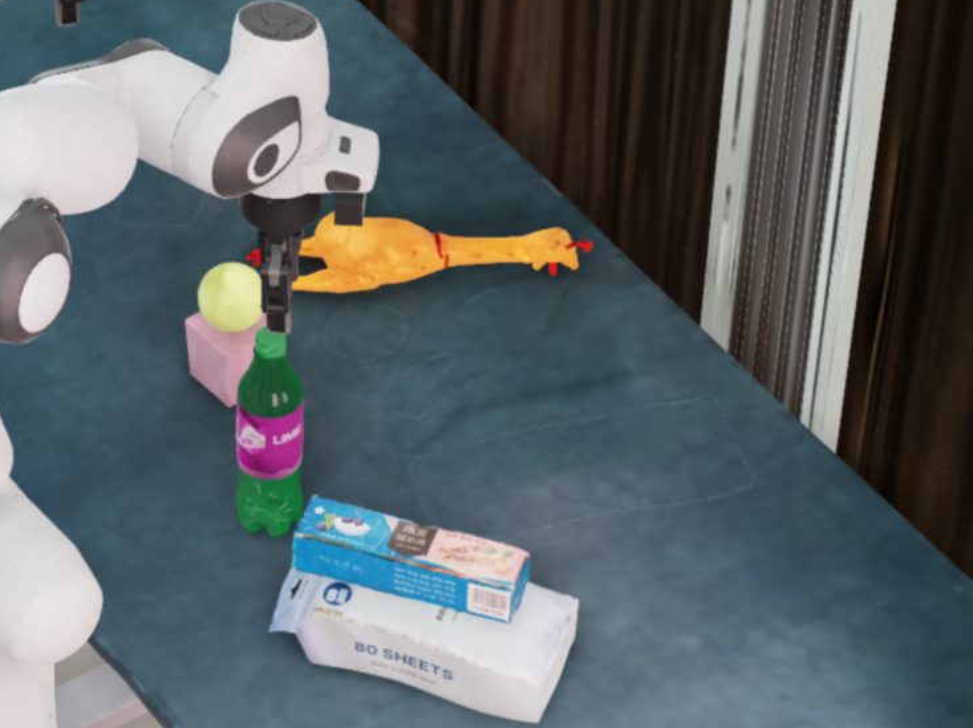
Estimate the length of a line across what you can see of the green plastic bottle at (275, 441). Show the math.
Physical size ≈ 6.2 cm
Endpoints: (236, 441), (302, 441)
Apparent size = 302 - 236 = 66 px
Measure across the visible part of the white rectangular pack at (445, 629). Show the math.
Physical size ≈ 27.4 cm
Endpoints: (284, 582), (563, 664)
Apparent size = sqrt((563 - 284)^2 + (664 - 582)^2) = 291 px
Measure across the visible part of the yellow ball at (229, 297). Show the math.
Physical size ≈ 6.6 cm
Endpoints: (228, 262), (231, 331)
Apparent size = sqrt((231 - 228)^2 + (331 - 262)^2) = 69 px
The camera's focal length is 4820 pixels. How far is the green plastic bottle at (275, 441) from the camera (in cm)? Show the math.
Distance from the camera = focal length * physical size / apparent size = 4820 * 6.2 / 66 = 452.8 cm
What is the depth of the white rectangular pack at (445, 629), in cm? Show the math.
Distance from the camera = focal length * physical size / apparent size = 4820 * 27.4 / 291 = 453.8 cm
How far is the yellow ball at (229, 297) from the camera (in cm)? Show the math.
Distance from the camera = focal length * physical size / apparent size = 4820 * 6.6 / 69 = 461.0 cm
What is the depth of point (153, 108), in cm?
417.7
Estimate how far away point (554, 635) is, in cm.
441.2
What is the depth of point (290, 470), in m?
4.517
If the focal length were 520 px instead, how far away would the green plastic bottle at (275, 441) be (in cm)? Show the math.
Distance from the camera = focal length * physical size / apparent size = 520 * 6.2 / 66 = 48.8 cm
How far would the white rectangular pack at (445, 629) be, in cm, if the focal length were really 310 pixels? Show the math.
Distance from the camera = focal length * physical size / apparent size = 310 * 27.4 / 291 = 29.2 cm
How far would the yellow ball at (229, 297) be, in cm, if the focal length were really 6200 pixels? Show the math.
Distance from the camera = focal length * physical size / apparent size = 6200 * 6.6 / 69 = 593.0 cm
